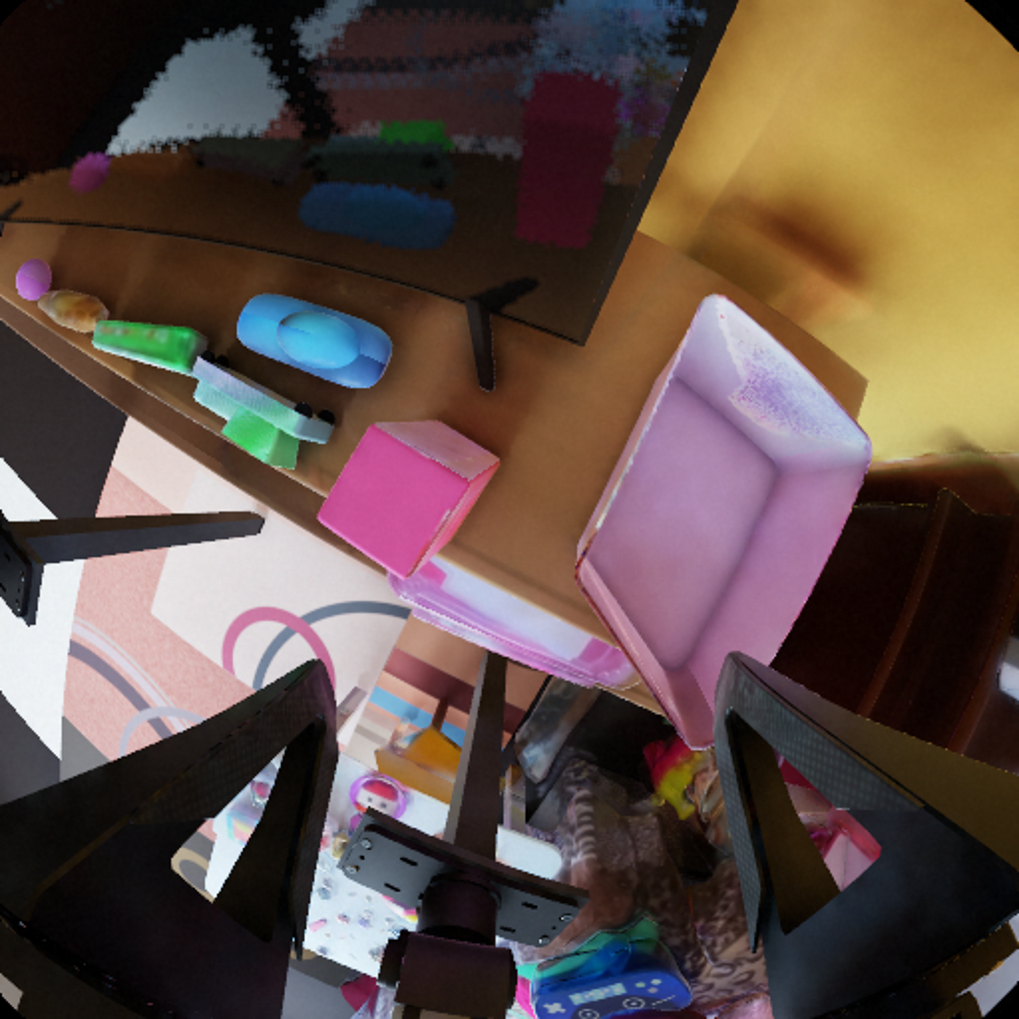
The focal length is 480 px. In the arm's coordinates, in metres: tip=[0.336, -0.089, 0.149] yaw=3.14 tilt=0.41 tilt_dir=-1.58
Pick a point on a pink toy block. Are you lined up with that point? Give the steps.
Pink toy block: pixel (393, 514)
Where the gripper would land: (518, 556)
Gap right in the image: about -0.059 m
Gap up in the image: about 0.033 m
Image right, in the arm's axes = (cos(yaw), sin(yaw)) = (cos(3.14), sin(3.14)) = (-1.000, 0.002)
Image up, in the arm's axes = (-sin(yaw), cos(yaw)) = (-0.002, -1.000)
Move = gap right * image right + gap up * image up = -0.059 * (-1.000, 0.002) + 0.033 * (-0.002, -1.000) = (0.059, -0.033) m
Goal = tip + move = (0.336, -0.089) + (0.059, -0.033) = (0.395, -0.122) m
Distance to move = sqrt(0.059^2 + (-0.033)^2) = 0.068 m
Lined up (within 0.02 m)? 0.068 >= 0.02, so no
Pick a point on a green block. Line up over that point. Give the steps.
Green block: pixel (186, 343)
Where the gripper would land: (518, 556)
Gap right in the image: about -0.255 m
Gap up in the image: about 0.168 m
Image right, in the arm's axes = (cos(yaw), sin(yaw)) = (cos(3.14), sin(3.14)) = (-1.000, 0.002)
Image up, in the arm's axes = (-sin(yaw), cos(yaw)) = (-0.002, -1.000)
Move = gap right * image right + gap up * image up = -0.255 * (-1.000, 0.002) + 0.168 * (-0.002, -1.000) = (0.255, -0.169) m
Goal = tip + move = (0.336, -0.089) + (0.255, -0.169) = (0.591, -0.258) m
Distance to move = sqrt(0.255^2 + (-0.169)^2) = 0.306 m
Already lined up (within 0.02 m)? 0.306 >= 0.02, so no
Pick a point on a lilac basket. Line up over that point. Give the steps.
Lilac basket: pixel (709, 458)
Where the gripper would land: (518, 556)
Gap right in the image: about 0.141 m
Gap up in the image: about 0.067 m
Image right, in the arm's axes = (cos(yaw), sin(yaw)) = (cos(3.14), sin(3.14)) = (-1.000, 0.002)
Image up, in the arm's axes = (-sin(yaw), cos(yaw)) = (-0.002, -1.000)
Move = gap right * image right + gap up * image up = 0.141 * (-1.000, 0.002) + 0.067 * (-0.002, -1.000) = (-0.141, -0.067) m
Goal = tip + move = (0.336, -0.089) + (-0.141, -0.067) = (0.195, -0.156) m
Distance to move = sqrt((-0.141)^2 + (-0.067)^2) = 0.156 m
Already lined up (within 0.02 m)? 0.156 >= 0.02, so no
